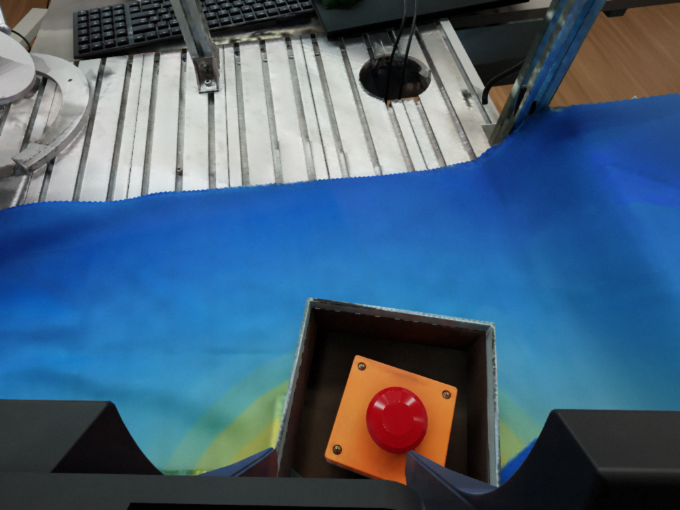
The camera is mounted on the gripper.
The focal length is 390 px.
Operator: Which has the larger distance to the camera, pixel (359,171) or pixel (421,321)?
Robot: Pixel (359,171)
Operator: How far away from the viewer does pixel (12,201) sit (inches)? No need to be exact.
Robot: About 18 inches
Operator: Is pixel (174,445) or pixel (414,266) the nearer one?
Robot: Pixel (174,445)
